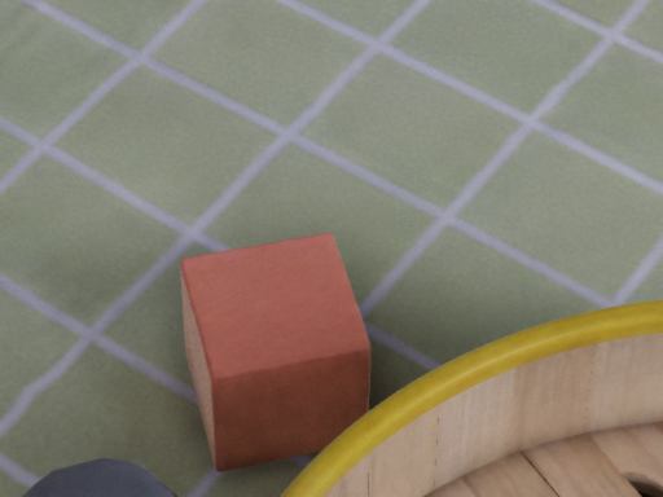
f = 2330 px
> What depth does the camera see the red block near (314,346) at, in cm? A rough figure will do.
50 centimeters
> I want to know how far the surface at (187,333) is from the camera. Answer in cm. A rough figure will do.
53 centimeters
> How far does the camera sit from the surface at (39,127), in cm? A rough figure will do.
59 centimeters
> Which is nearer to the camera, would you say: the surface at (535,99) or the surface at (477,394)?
The surface at (477,394)
